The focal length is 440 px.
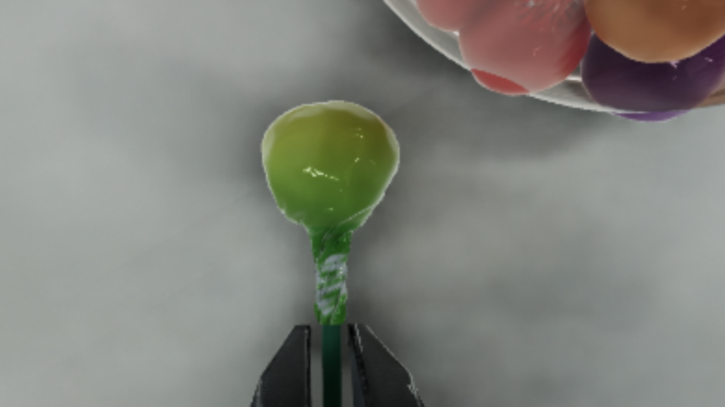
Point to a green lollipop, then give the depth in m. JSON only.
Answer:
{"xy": [300, 160], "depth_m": 0.073}

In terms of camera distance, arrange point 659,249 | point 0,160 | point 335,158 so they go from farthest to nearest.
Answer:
point 659,249, point 0,160, point 335,158

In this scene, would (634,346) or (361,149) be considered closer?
(361,149)

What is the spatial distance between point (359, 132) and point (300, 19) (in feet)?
0.17

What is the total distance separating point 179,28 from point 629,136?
0.12m

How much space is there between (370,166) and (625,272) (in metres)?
0.07

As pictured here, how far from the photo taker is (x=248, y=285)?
0.10m

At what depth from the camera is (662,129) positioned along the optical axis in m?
0.12

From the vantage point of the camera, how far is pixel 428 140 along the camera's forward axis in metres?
0.11

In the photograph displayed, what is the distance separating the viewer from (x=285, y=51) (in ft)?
0.35

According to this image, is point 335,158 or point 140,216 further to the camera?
point 140,216

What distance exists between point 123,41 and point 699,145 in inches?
5.69

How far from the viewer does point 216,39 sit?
0.342 ft

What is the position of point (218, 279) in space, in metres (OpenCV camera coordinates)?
(-0.034, 0.018, 0.099)

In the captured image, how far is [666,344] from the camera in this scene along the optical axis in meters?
0.11

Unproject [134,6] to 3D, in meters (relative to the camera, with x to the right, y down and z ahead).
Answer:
(-0.058, -0.050, 0.102)

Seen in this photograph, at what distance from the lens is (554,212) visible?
11.3 centimetres

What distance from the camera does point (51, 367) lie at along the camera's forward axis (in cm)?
9.2
